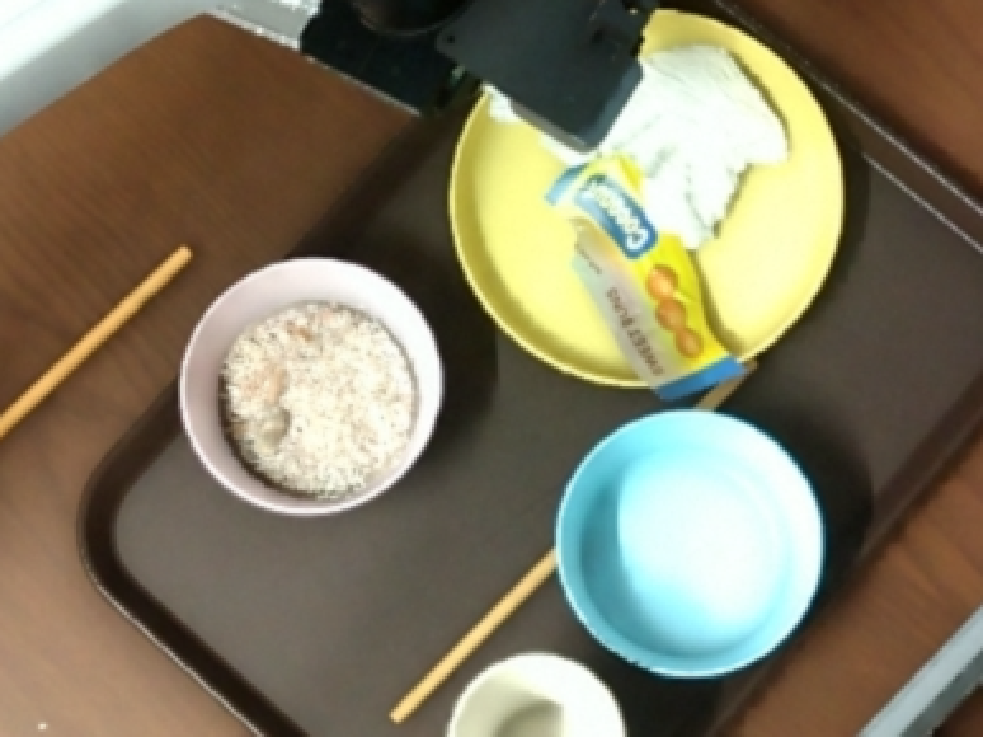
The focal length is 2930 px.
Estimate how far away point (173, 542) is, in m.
1.371
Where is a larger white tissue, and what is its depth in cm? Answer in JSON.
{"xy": [676, 100], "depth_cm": 139.7}
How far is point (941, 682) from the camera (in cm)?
124.3
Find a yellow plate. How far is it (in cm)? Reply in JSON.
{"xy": [748, 301], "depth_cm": 138.4}
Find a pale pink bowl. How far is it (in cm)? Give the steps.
Pixel: (199, 359)
Edges: (180, 386), (441, 386)
Size in pixels = 441 - 180 = 261 px
Actual size ≈ 12.0 cm
Depth = focal length * actual size / size in pixels = 2930 * 12.0 / 261 = 134.7 cm
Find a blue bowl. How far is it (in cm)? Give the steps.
Pixel: (732, 557)
Edges: (556, 543), (822, 543)
Size in pixels = 822 - 556 = 266 px
Actual size ≈ 11.9 cm
Depth = focal length * actual size / size in pixels = 2930 * 11.9 / 266 = 131.1 cm
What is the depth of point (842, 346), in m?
1.381
